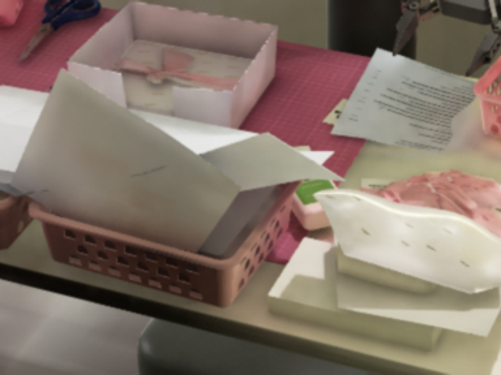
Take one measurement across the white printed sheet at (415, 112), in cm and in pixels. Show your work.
True span ≈ 13.3 cm
Opposite edges: (353, 90), (451, 125)
Span in the image = √((451 - 353)² + (125 - 90)²) = 104 px
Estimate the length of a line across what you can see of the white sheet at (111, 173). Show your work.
True span ≈ 20.8 cm
Opposite edges: (35, 126), (209, 234)
Span in the image = √((209 - 35)² + (234 - 126)²) = 205 px
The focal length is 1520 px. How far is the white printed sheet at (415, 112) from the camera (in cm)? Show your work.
Depth = focal length × true span / span in the image = 1520 × 13.3 / 104 = 194.4 cm
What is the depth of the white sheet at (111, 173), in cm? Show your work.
Depth = focal length × true span / span in the image = 1520 × 20.8 / 205 = 154.2 cm
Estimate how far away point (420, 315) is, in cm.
150.8
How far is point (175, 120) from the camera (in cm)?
178.5
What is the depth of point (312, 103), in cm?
192.6
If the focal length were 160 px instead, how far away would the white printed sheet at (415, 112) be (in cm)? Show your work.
Depth = focal length × true span / span in the image = 160 × 13.3 / 104 = 20.5 cm
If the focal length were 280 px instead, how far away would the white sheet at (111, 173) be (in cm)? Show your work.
Depth = focal length × true span / span in the image = 280 × 20.8 / 205 = 28.4 cm
